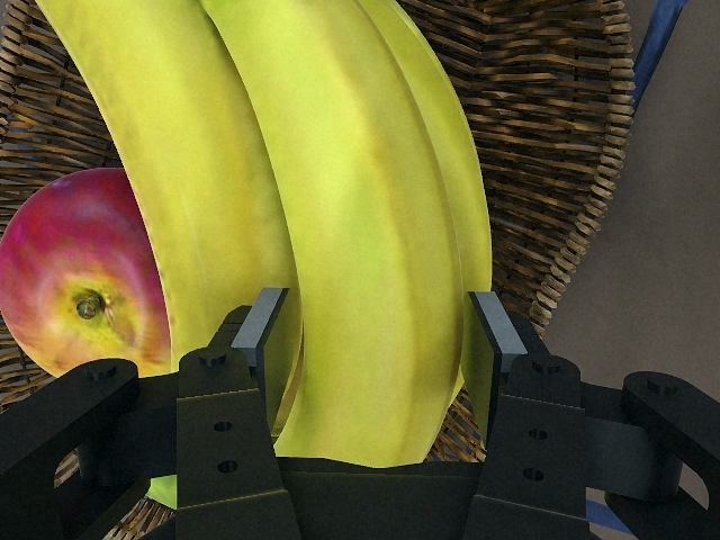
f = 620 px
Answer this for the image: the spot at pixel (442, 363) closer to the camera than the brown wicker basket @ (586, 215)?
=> yes
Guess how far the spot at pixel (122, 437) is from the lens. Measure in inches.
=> 4.2 inches
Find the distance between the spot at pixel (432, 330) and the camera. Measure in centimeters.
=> 13.3 centimeters
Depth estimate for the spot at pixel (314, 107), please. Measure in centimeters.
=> 12.8 centimeters
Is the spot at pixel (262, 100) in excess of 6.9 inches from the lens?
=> no
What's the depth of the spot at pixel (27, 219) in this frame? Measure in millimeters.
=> 179 millimeters
